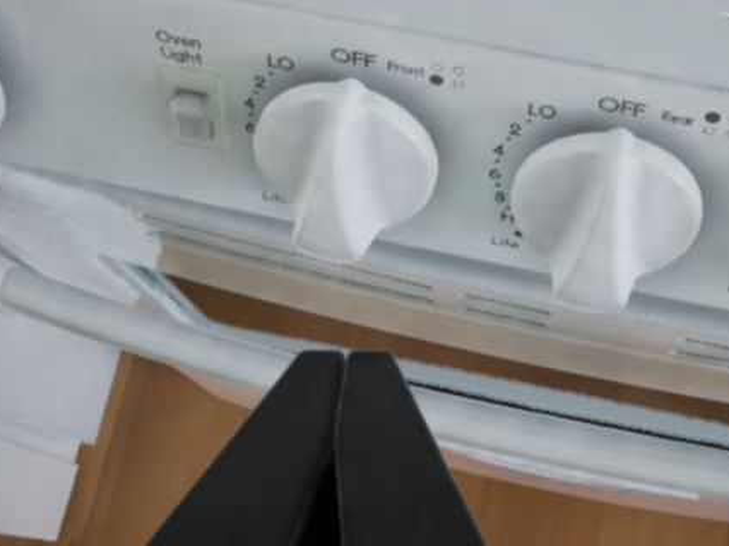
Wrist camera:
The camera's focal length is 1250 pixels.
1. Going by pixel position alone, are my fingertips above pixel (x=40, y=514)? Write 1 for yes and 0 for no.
1
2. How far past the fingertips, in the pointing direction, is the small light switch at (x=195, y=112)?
~21.2 centimetres
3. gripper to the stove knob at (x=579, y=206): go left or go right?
right
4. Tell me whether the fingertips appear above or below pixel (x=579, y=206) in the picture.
below
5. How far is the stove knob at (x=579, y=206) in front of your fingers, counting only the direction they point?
~18.0 centimetres
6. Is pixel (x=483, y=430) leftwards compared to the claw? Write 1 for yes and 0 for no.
0
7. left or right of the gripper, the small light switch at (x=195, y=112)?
left
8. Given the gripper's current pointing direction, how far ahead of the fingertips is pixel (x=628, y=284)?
~17.8 centimetres
